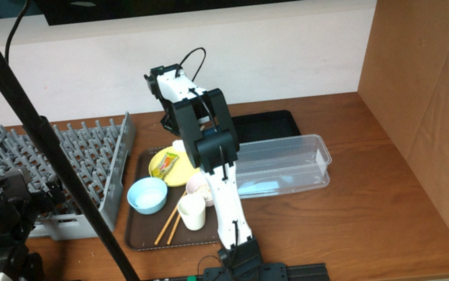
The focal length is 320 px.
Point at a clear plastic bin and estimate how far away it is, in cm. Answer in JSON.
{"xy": [269, 166], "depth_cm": 108.3}
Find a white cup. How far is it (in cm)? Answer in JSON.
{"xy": [194, 207], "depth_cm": 94.7}
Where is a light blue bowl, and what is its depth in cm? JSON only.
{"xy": [142, 195], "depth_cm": 103.3}
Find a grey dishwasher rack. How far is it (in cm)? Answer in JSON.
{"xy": [112, 176], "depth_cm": 98.6}
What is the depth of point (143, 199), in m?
1.020
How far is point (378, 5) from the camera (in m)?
1.114
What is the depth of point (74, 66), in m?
1.219
